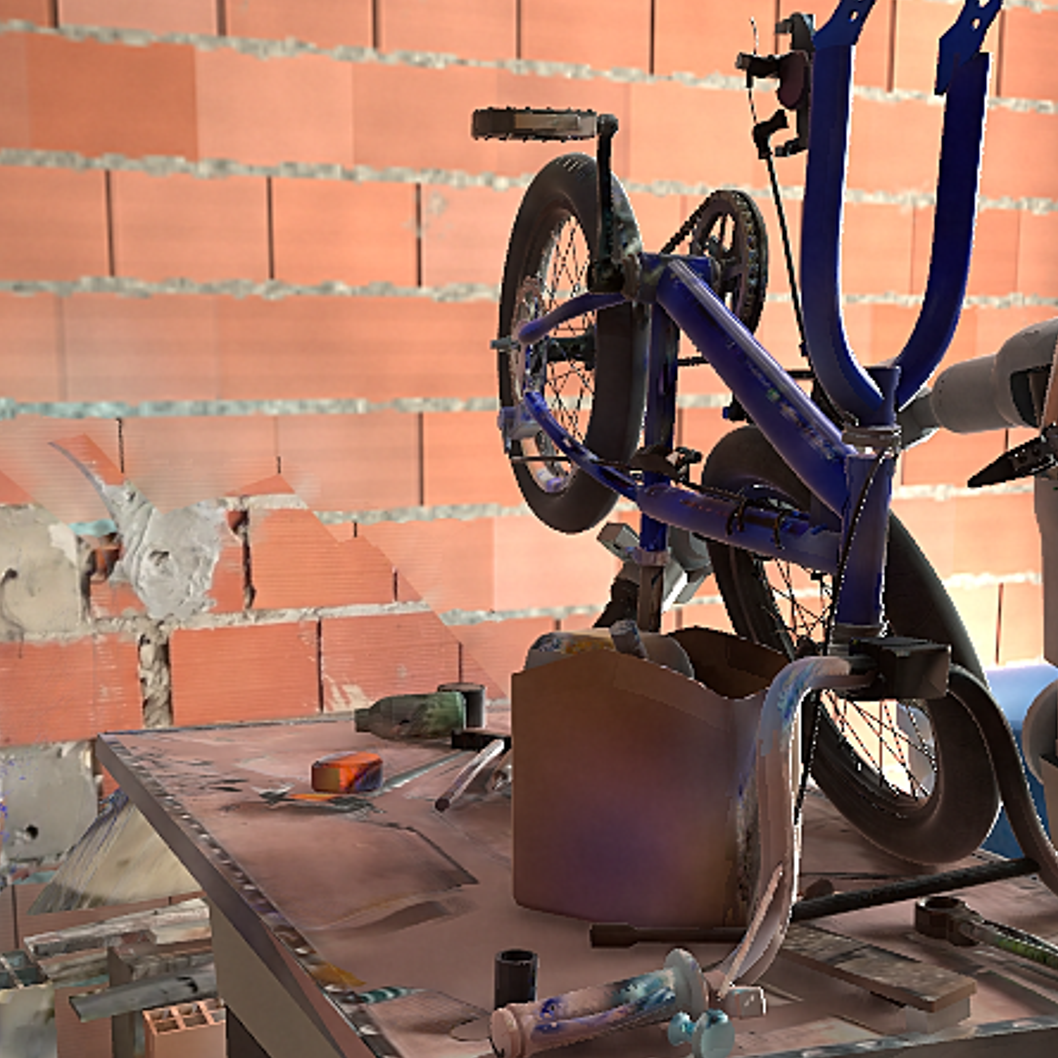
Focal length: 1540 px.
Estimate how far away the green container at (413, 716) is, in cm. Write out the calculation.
Physical size: about 11.2 cm
Edges: (373, 719), (465, 714)
Size in the image = sqrt((465 - 373)^2 + (719 - 714)^2) = 92 px
Depth = focal length * physical size / size in the image = 1540 * 11.2 / 92 = 187.5 cm
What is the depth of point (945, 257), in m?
1.057
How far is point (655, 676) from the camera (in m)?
1.098
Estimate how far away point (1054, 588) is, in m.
1.501
